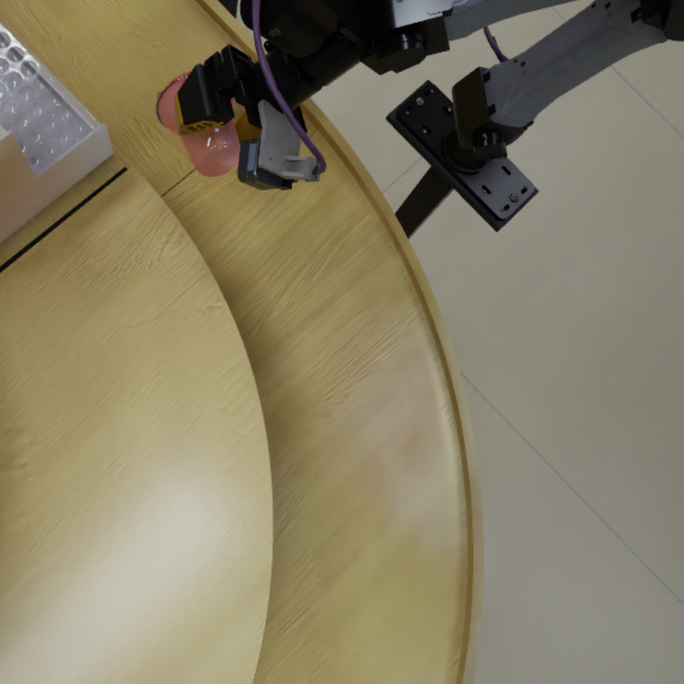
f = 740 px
I want to know how far the point at <325, 336> is from the camera. No need to be exact.
It's about 90 centimeters away.
Along the viewing direction, how far away is the point at <288, 395>? No need to be exact.
Its depth is about 88 centimeters.
The point at <335, 256> nearer to the lens than the point at <427, 6>?
no
